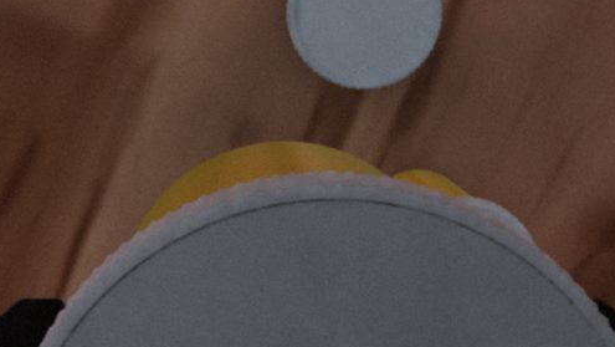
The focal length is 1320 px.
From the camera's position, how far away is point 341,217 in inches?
3.47

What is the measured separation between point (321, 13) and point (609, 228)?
10.4cm

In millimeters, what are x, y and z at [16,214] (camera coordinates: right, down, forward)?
(-64, 9, 288)

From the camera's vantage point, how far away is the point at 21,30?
0.929 feet

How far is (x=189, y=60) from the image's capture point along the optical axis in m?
0.29

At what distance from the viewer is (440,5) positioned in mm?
225

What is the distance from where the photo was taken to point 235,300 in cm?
8.8

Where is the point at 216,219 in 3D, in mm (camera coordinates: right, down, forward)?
(-6, 3, 87)

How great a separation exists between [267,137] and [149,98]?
0.03 meters

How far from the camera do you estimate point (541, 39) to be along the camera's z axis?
0.952ft

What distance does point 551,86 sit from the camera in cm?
29.1

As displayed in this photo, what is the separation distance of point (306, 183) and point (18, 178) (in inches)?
8.21

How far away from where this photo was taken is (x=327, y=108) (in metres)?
0.29

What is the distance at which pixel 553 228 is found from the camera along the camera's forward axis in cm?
29.5

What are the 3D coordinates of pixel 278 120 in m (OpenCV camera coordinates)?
(-0.006, -0.012, 0.289)
